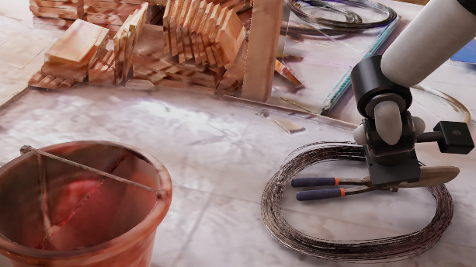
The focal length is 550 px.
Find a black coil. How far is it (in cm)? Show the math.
Pixel: (307, 3)
Opposite edges: (288, 6), (396, 15)
Apparent size = sqrt((396 - 288)^2 + (15 - 6)^2) = 108 px
Actual size ≈ 33.6 cm
Distance from the camera = focal length * actual size / apparent size = 550 * 33.6 / 108 = 171.1 cm
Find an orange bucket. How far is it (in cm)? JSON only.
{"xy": [92, 196], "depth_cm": 79.8}
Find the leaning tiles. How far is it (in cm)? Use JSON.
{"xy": [215, 39], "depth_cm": 124.4}
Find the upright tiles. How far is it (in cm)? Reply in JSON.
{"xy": [131, 30], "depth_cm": 125.7}
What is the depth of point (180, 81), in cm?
128.9
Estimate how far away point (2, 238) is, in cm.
60.4
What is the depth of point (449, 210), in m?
0.867
